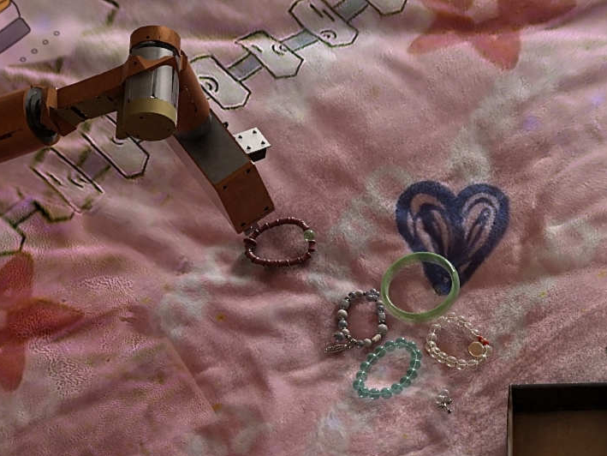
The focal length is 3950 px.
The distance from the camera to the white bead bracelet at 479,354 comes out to 3.73 meters.
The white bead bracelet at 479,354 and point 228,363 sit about 0.24 meters from each other.
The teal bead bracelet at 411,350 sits 3.76 meters from the camera.
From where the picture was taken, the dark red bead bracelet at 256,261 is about 3.84 meters away.
